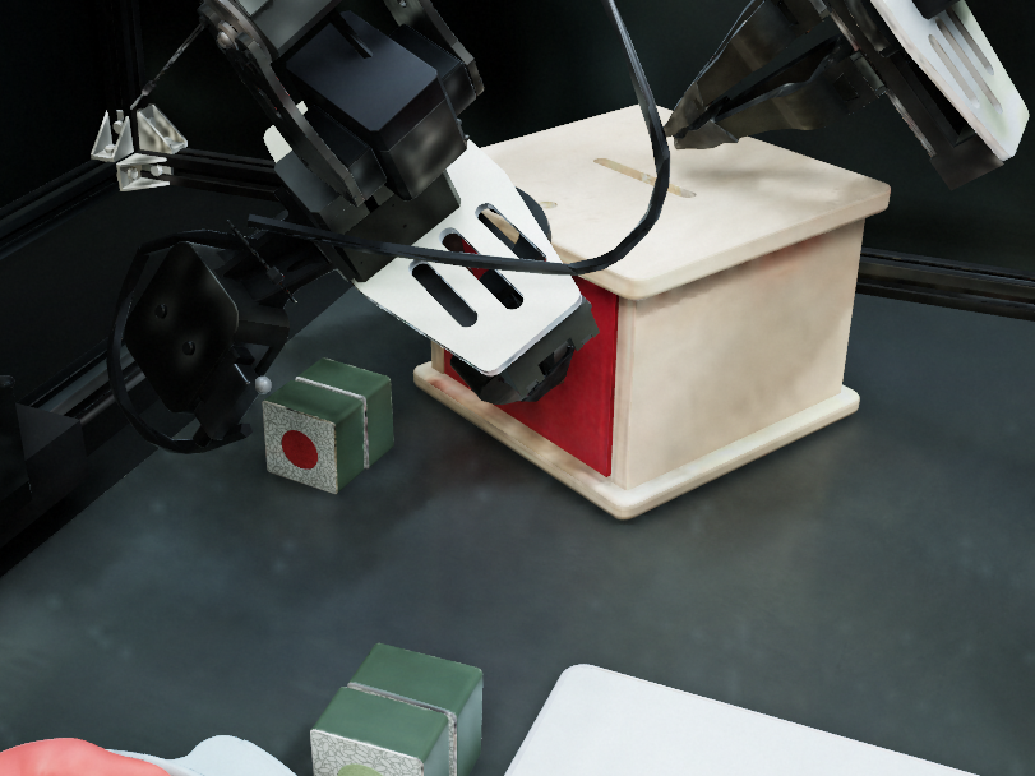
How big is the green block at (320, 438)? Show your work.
True size ≈ 4.4 cm
Opposite edges: (264, 422), (363, 451)
Size in pixels = √((363 - 264)² + (451 - 422)²) = 103 px
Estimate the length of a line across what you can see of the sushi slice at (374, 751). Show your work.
True size ≈ 4.1 cm
Opposite edges: (311, 751), (449, 751)
Size in pixels = 449 - 311 = 138 px
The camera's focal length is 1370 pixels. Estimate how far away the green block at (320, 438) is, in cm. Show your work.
Distance = focal length × true size / size in pixels = 1370 × 4.4 / 103 = 58.5 cm
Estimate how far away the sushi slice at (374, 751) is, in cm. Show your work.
Distance = focal length × true size / size in pixels = 1370 × 4.1 / 138 = 40.7 cm
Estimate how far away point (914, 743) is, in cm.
44.5
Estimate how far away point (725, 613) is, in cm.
50.5
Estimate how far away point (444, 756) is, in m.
0.414
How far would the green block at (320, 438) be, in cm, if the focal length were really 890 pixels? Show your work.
Distance = focal length × true size / size in pixels = 890 × 4.4 / 103 = 38.0 cm
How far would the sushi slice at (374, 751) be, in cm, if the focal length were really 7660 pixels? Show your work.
Distance = focal length × true size / size in pixels = 7660 × 4.1 / 138 = 227.6 cm
